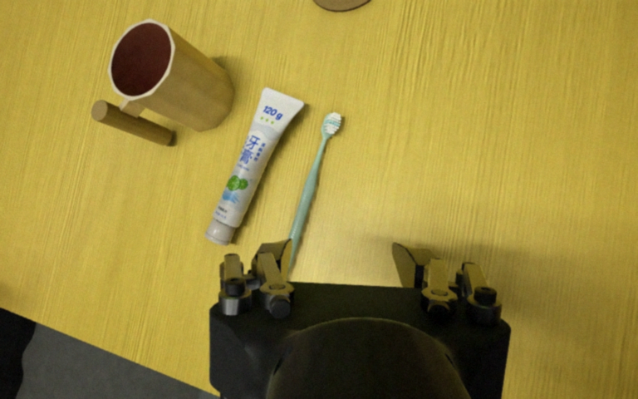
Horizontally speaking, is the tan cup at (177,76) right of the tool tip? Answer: No
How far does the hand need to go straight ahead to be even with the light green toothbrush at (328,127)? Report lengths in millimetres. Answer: About 162 mm
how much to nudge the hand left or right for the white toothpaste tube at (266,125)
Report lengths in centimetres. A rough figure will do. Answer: Left 7 cm
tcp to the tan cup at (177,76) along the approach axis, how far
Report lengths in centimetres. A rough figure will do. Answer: About 15 cm
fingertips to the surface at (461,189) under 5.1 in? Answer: No
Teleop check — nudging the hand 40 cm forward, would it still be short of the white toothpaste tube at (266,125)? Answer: No
